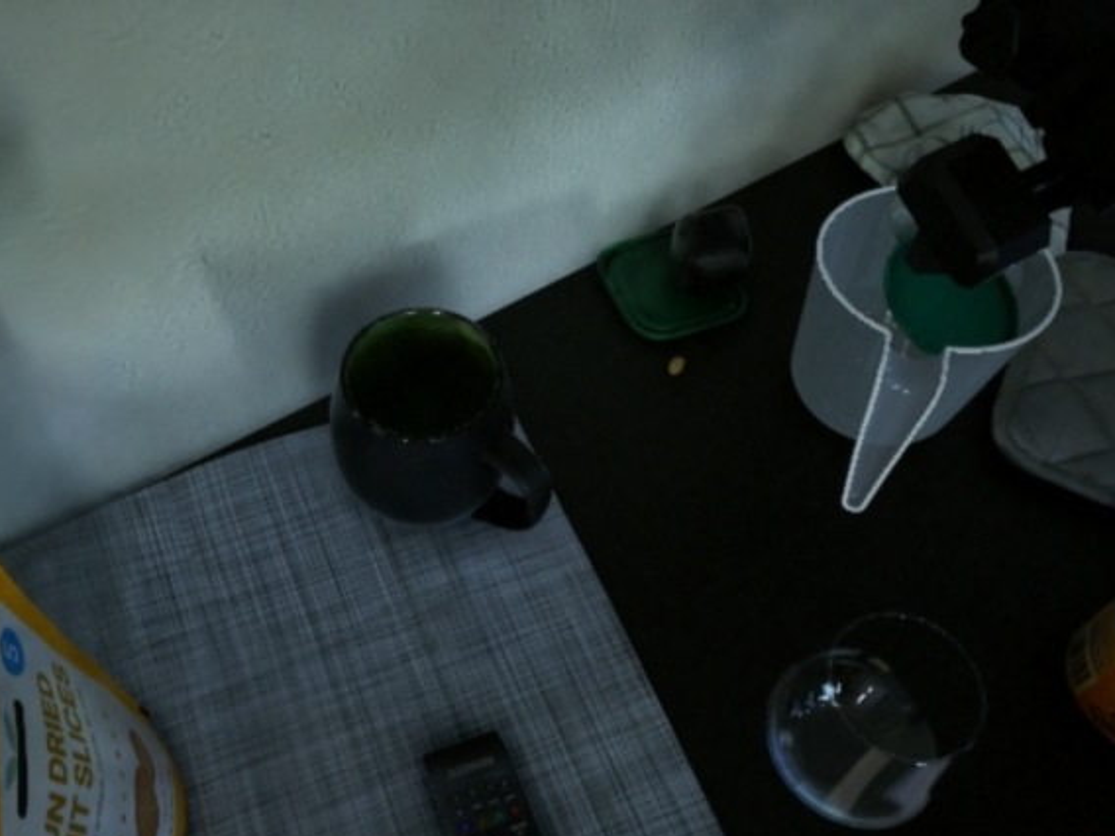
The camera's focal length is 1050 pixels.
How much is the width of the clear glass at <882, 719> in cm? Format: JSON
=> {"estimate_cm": 10.7}
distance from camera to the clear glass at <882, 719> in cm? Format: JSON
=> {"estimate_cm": 56.0}
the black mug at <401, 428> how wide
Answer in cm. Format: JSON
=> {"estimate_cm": 10.1}
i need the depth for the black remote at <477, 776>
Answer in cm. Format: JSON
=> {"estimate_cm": 52.9}
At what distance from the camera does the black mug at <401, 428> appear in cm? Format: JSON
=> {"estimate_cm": 65.4}
